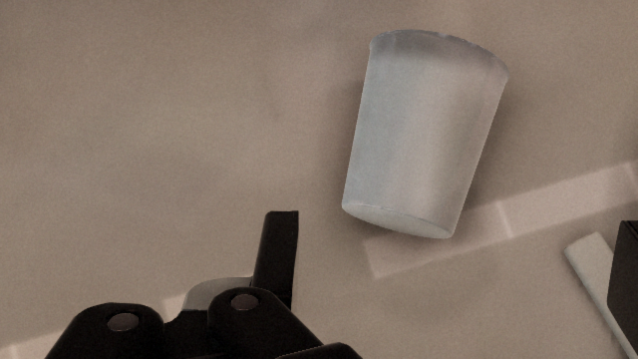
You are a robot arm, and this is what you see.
[INFO] farther of the surface at (359, 208) and the surface at (513, 81): the surface at (513, 81)
[INFO] farther of the white tapered cylinder at (399, 188) and the surface at (358, 18): the surface at (358, 18)
[INFO] measured distance the surface at (325, 286) to the surface at (358, 18): 9.4 centimetres
[INFO] camera depth of the surface at (478, 253): 24.1 centimetres
[INFO] viewer distance to the surface at (587, 330): 23.4 centimetres
[INFO] the surface at (513, 81) / the white tapered cylinder at (399, 188) distance: 7.4 centimetres
[INFO] depth of the surface at (325, 286): 23.8 centimetres
[INFO] depth at the surface at (599, 110): 25.5 centimetres
